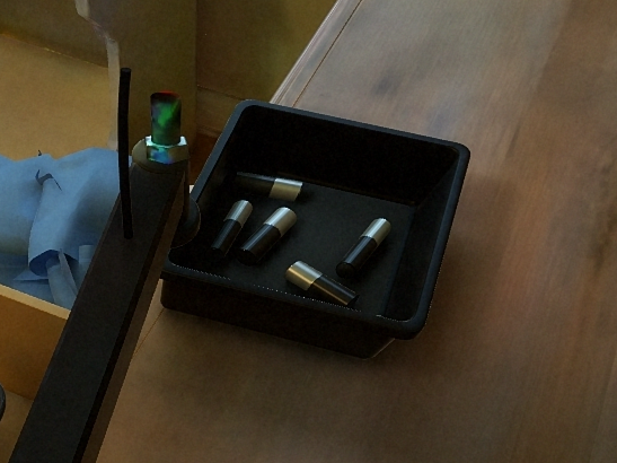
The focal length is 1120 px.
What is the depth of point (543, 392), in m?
0.671
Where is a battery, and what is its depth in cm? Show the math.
Location: (307, 279)
Endpoints: (289, 267), (352, 304)
Apparent span = sqrt((352 - 289)**2 + (304 - 267)**2) = 73 px
Physical span ~ 4.8 cm
Depth = focal length * physical span / apparent span = 1120 * 4.8 / 73 = 73.6 cm
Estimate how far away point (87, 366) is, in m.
0.373
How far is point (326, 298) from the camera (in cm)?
70.9
